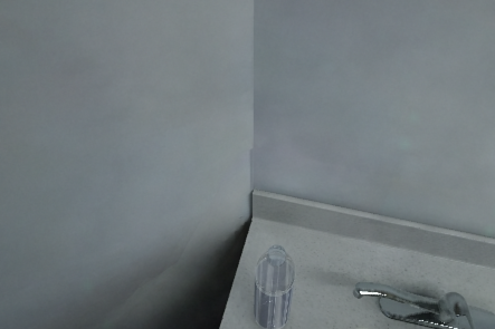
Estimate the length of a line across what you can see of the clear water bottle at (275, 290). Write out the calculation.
Real span ≈ 6.7 cm
Edges: (254, 290), (292, 291)
Apparent span = sqrt((292 - 254)^2 + (291 - 290)^2) = 38 px
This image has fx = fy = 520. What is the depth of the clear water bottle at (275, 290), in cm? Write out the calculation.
Depth = focal length * real span / apparent span = 520 * 6.7 / 38 = 91.7 cm
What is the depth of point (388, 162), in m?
0.976
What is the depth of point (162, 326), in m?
1.392
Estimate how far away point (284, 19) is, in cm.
77.3
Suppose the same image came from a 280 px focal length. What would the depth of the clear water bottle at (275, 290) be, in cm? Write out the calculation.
Depth = focal length * real span / apparent span = 280 * 6.7 / 38 = 49.4 cm
